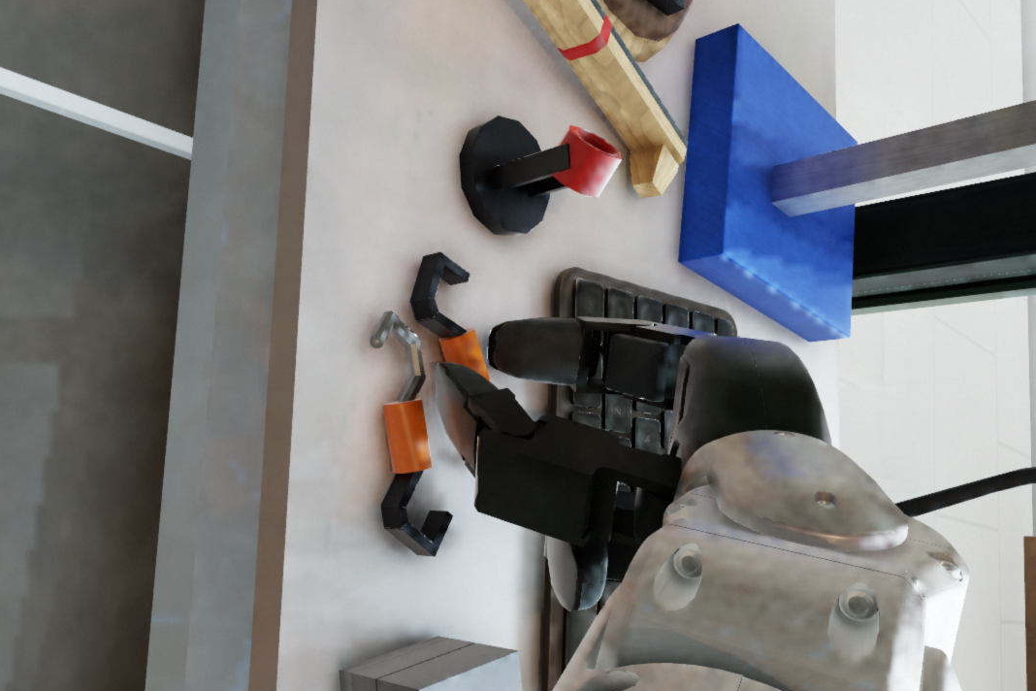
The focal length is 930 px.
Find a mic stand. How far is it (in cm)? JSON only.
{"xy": [519, 204], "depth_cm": 35.6}
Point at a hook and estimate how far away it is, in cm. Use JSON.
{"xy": [410, 443], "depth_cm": 30.4}
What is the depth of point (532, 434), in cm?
27.0
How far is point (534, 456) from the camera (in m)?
0.259
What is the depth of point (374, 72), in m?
0.320
